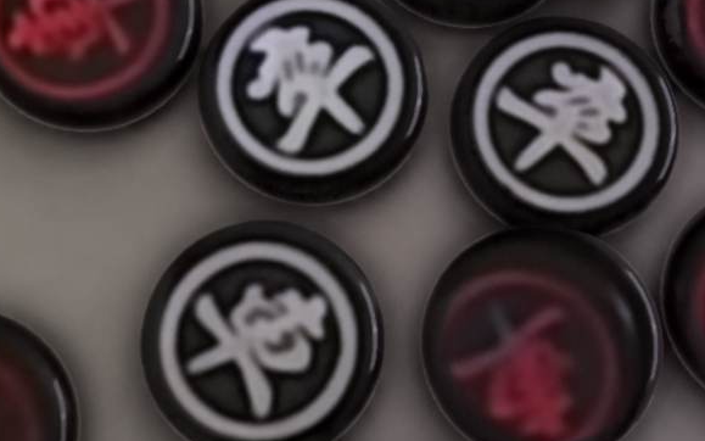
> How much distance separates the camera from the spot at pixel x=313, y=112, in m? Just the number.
0.205
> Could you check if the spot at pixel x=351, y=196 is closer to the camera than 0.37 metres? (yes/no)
yes
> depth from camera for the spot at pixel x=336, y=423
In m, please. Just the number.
0.194
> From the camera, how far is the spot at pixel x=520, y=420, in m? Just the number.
0.194
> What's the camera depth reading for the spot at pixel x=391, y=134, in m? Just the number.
0.205
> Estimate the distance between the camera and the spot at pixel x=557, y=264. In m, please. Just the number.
0.200
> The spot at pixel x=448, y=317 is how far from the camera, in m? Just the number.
0.197
